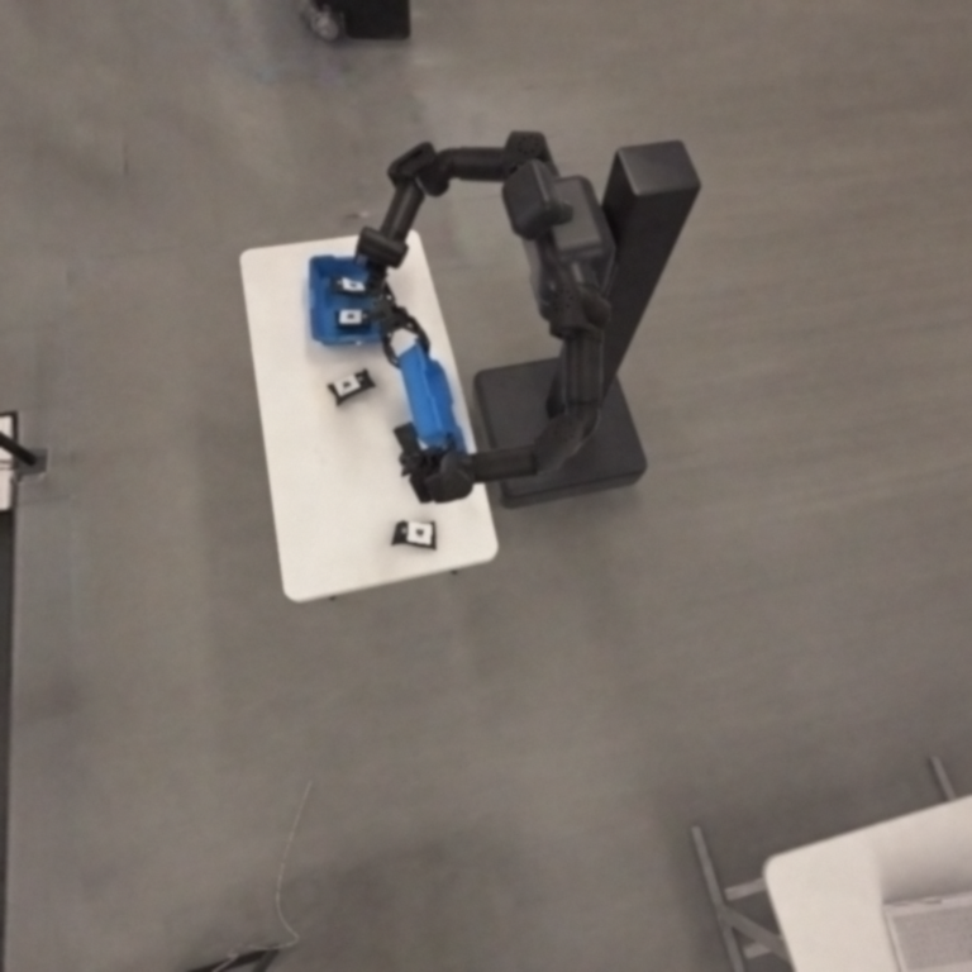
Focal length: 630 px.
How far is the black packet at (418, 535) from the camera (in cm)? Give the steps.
Physical size ~ 11.9 cm
Edge pixels: (393, 535), (436, 535)
Size in pixels = 436 - 393 = 43 px
Distance = focal length * physical size / size in pixels = 630 * 11.9 / 43 = 174.3 cm
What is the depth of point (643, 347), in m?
2.997
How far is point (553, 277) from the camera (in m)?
1.475
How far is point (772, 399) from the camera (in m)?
2.947
